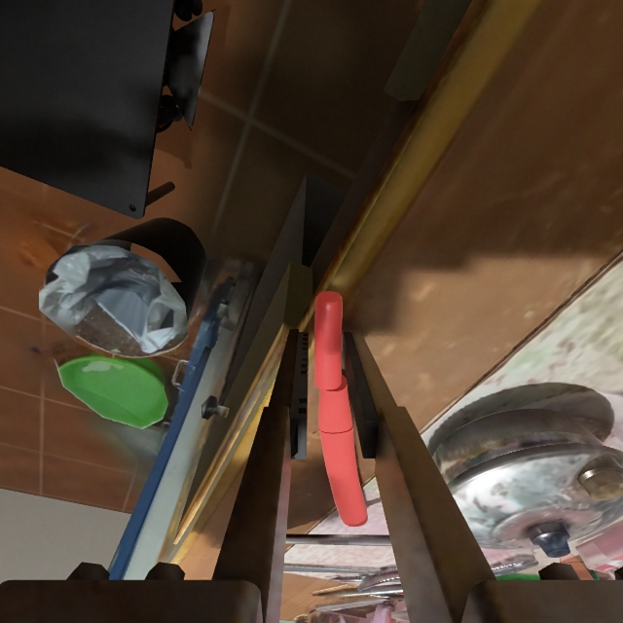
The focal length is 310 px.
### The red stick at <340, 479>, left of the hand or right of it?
right

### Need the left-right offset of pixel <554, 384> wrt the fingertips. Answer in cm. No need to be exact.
right 10

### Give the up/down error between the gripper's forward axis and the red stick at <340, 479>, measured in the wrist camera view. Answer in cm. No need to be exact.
down 9

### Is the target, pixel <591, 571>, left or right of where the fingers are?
right

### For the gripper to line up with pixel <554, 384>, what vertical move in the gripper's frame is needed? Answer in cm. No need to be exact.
down 2

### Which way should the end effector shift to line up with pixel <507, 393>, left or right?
right

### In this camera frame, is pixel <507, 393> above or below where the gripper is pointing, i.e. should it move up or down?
down

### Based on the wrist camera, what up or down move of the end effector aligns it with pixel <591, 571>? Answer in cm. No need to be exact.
down 23

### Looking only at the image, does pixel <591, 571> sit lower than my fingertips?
yes

